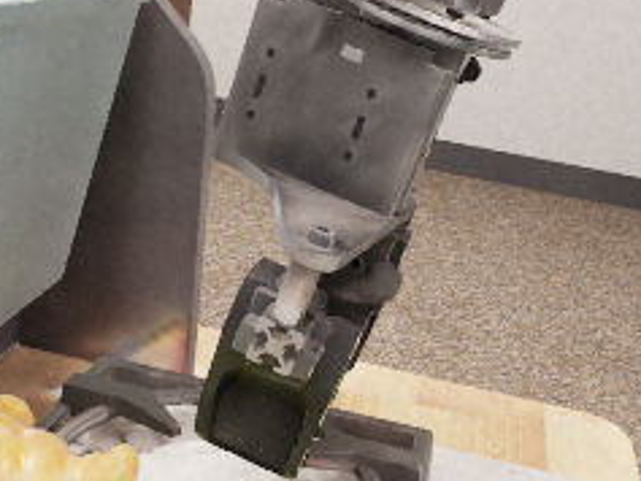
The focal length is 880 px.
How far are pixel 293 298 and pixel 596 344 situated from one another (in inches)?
66.49

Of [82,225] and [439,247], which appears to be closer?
[82,225]

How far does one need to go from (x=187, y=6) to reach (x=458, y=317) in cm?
101.4

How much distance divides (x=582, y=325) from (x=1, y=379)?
161.9 centimetres

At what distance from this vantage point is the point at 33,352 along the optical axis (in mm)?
392

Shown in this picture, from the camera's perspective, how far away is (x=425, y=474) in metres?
0.31

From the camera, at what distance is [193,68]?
33.8 cm

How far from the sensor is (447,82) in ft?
0.61

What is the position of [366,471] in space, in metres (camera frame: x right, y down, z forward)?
(0.016, 0.079, 0.299)

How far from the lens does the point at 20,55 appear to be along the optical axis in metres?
0.25

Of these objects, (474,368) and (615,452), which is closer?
(615,452)

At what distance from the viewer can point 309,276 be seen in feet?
0.56

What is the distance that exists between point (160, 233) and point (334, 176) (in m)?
0.18

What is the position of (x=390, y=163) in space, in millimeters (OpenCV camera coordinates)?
(15, -17, 193)

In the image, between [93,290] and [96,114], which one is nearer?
[96,114]

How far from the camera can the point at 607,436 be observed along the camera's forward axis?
394 mm

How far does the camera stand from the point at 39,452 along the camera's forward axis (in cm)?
24.2
